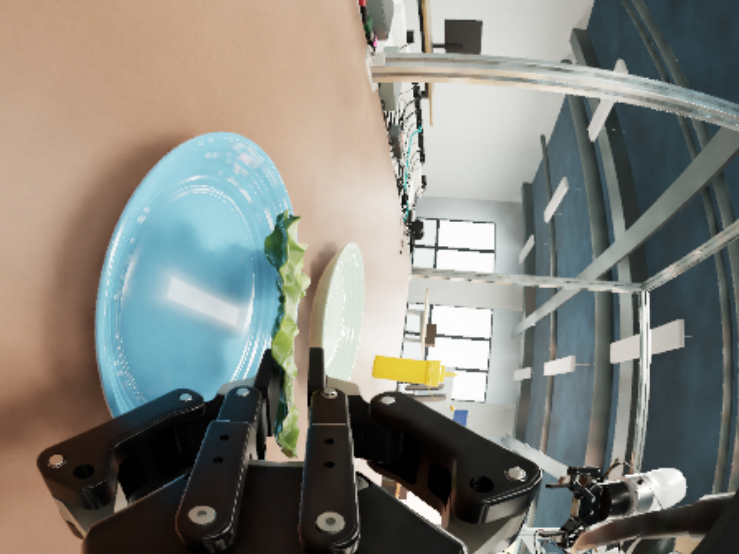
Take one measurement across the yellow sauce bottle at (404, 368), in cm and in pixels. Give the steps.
Actual span ≈ 13.5 cm
Edges: (373, 365), (429, 372)
Span in the image = √((429 − 373)² + (372 − 365)²) = 56 px
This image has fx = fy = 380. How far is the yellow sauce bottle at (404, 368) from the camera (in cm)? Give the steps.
Distance from the camera = focal length × actual span ÷ span in the image = 380 × 13.5 ÷ 56 = 91.6 cm
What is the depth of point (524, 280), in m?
1.580
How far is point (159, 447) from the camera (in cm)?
10.1
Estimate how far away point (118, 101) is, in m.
0.137
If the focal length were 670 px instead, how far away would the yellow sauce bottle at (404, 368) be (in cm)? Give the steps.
Distance from the camera = focal length × actual span ÷ span in the image = 670 × 13.5 ÷ 56 = 161.5 cm
